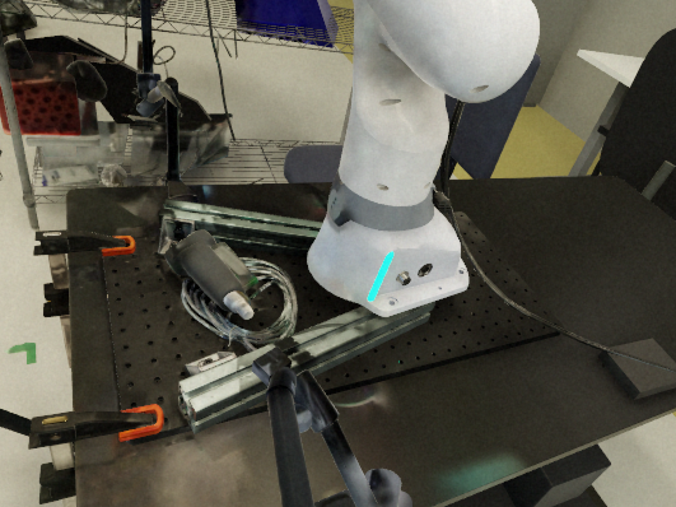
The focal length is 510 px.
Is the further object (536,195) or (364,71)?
(536,195)

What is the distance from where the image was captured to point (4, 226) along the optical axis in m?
1.809

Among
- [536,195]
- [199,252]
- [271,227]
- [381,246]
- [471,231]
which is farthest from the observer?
[536,195]

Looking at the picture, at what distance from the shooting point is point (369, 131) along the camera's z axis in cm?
52.1

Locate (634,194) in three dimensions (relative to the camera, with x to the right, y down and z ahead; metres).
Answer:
(0.734, -0.146, 1.196)

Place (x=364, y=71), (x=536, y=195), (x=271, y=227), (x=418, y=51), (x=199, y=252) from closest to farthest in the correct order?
1. (x=418, y=51)
2. (x=364, y=71)
3. (x=199, y=252)
4. (x=271, y=227)
5. (x=536, y=195)

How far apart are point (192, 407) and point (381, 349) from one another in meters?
0.243

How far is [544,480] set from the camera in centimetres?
107.7

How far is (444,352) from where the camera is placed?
0.666 meters

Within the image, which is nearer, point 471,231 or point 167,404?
point 167,404

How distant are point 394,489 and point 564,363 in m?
0.450

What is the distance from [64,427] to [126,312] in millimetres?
169

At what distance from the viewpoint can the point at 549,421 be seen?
627 millimetres

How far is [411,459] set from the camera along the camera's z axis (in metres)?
0.556

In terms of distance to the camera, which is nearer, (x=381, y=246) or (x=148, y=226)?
(x=381, y=246)

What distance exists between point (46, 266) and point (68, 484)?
1350mm

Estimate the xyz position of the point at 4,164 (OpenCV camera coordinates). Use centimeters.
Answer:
(-123.5, -33.1, 205.3)

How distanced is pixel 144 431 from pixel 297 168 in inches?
44.04

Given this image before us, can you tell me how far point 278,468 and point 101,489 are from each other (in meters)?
0.288

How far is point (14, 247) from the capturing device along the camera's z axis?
5.722 feet

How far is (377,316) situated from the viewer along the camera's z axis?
2.146ft

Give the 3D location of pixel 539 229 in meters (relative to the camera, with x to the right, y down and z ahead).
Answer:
(0.398, -0.046, 0.976)

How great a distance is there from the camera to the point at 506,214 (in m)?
0.995
